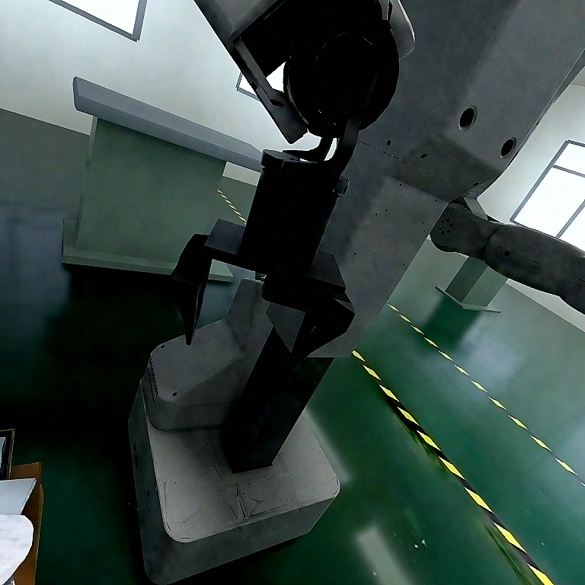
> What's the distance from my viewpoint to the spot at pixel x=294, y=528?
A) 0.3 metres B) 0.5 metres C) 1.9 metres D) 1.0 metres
D
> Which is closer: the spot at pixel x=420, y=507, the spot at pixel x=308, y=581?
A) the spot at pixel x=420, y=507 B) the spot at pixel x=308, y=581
B
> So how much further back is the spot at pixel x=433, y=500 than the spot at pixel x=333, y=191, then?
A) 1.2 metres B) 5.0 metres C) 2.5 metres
A
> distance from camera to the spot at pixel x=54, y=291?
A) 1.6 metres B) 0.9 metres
A
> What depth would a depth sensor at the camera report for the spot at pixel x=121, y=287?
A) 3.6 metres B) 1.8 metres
B
